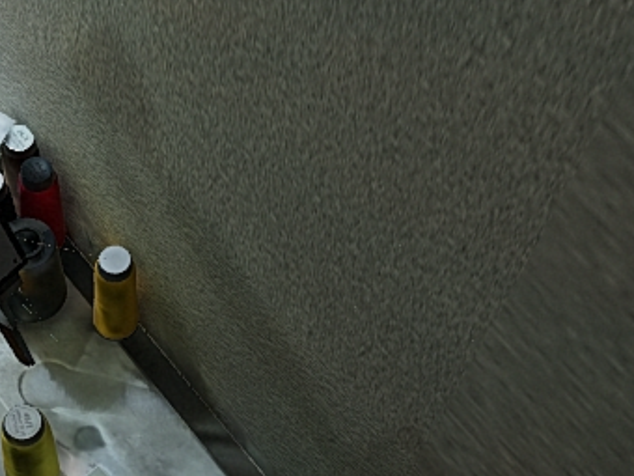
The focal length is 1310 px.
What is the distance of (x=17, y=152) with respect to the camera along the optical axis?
1.232m

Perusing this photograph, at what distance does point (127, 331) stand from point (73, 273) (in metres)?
0.092

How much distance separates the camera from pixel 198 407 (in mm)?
1263

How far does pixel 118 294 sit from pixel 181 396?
0.130 meters

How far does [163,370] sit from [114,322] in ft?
0.231

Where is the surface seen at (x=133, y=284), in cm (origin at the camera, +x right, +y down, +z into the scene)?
(-17.0, 4.3, 121.1)

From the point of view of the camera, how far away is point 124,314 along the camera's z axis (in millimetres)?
1244

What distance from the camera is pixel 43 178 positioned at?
121.6 centimetres

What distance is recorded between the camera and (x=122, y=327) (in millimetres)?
1264

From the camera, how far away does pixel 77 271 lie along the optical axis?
131.9cm

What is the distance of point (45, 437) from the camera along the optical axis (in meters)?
1.111

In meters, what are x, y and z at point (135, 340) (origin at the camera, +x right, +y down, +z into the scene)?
(-0.179, 0.101, 1.290)

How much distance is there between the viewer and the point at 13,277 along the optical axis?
1029 millimetres
